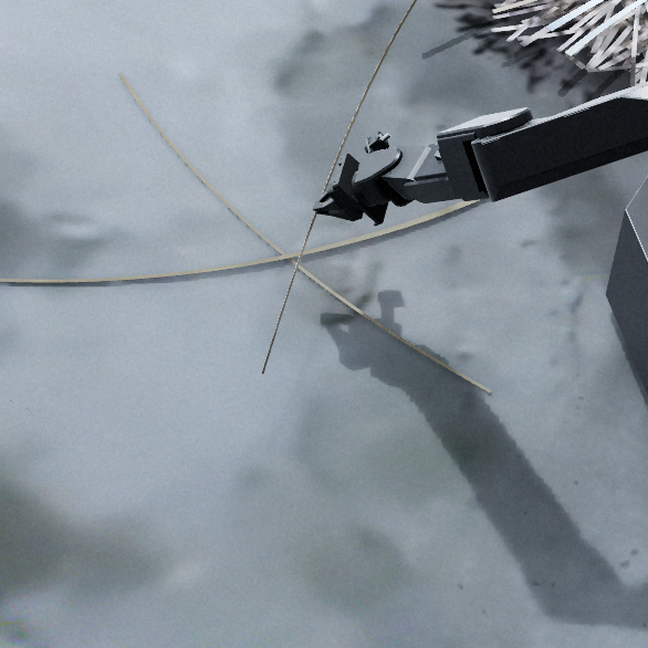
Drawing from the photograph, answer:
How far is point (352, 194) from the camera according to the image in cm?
402.4

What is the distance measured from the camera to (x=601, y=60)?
4.453m

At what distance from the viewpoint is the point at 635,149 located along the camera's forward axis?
12.023 ft

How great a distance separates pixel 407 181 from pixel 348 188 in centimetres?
11.8

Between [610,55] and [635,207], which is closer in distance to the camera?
[635,207]

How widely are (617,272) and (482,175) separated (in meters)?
0.495

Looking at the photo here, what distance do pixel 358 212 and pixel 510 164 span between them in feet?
1.408

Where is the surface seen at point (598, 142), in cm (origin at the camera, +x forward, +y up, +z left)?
(365.4, 24.4, -36.8)

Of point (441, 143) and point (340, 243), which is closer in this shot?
point (441, 143)

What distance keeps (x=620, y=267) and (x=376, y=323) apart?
385 mm

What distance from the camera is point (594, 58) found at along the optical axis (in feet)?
14.726

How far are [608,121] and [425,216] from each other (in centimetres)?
71.0

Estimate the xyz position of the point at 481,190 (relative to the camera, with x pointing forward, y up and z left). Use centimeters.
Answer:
(375.0, 18.3, -21.7)

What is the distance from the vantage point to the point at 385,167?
3.970 metres

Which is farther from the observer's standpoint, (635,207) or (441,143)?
(635,207)

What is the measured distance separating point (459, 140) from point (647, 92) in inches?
10.71

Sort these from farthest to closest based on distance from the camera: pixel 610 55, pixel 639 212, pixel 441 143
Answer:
pixel 610 55 → pixel 639 212 → pixel 441 143

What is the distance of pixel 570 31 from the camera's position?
452.3cm

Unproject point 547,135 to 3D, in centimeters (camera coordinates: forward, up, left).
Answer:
(366.0, 25.3, -30.1)

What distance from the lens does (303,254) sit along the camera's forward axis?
4.253 metres

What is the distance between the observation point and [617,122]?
3.647 m

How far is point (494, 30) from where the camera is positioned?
4.521m

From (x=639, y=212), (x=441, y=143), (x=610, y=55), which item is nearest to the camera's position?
(x=441, y=143)
